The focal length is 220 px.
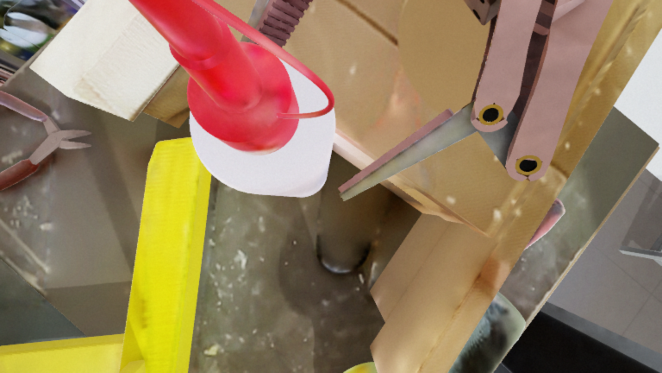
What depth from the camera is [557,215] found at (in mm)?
239

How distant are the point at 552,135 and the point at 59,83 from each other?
258mm

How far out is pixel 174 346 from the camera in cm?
20.0

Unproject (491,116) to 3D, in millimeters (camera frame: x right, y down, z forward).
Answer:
(49, -21, 66)

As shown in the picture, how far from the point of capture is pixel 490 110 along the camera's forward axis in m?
0.066

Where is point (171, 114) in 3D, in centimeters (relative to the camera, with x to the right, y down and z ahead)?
(-17.3, -7.8, 23.5)

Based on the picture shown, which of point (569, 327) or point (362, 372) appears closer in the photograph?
point (362, 372)

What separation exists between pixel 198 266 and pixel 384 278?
20.3cm

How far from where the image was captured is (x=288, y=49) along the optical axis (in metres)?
0.145

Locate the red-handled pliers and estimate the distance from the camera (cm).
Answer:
(49,142), 24.3 cm

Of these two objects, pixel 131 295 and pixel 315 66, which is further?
pixel 131 295

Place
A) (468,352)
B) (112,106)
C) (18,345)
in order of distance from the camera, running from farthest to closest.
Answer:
(18,345), (468,352), (112,106)

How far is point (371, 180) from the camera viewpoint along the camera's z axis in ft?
0.314

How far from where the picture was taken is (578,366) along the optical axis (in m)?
0.328

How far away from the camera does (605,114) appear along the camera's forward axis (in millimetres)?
147

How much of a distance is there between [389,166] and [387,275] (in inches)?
7.34

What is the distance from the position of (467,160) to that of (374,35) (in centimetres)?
10.6

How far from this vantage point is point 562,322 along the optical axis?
0.372 m
